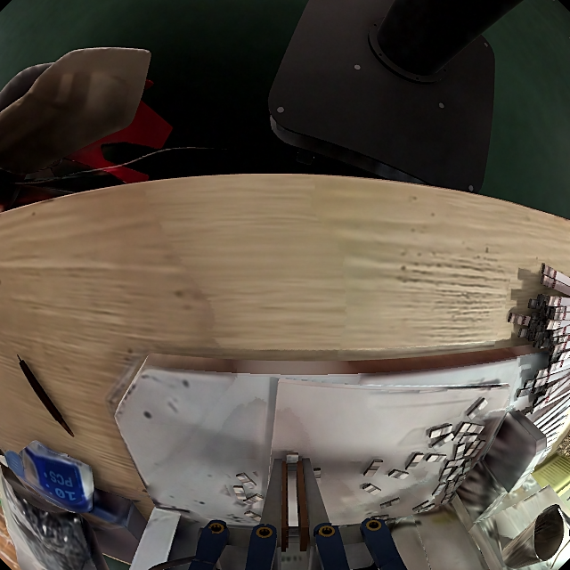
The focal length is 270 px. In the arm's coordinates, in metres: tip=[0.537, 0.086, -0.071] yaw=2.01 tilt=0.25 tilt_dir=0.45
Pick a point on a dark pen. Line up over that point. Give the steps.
Dark pen: pixel (26, 370)
Spot straight below the gripper: (291, 466)
Error right in the image ≈ -0.213 m
Error up in the image ≈ 0.036 m
Image right, in the arm's axes = (cos(yaw), sin(yaw)) = (cos(2.01), sin(2.01)) = (-0.425, 0.905)
Image up, in the arm's axes = (-sin(yaw), cos(yaw)) = (-0.905, -0.425)
Move = error right × image right + error up × image up = -0.213 × (-0.425, 0.905) + 0.036 × (-0.905, -0.425) = (0.058, -0.208) m
Goal = tip + move = (0.537, 0.086) + (0.058, -0.208) = (0.595, -0.122) m
Length of the move = √(0.058² + (-0.208)²) = 0.216 m
Already lined up (within 0.02 m)? 0.216 ≥ 0.02, so no
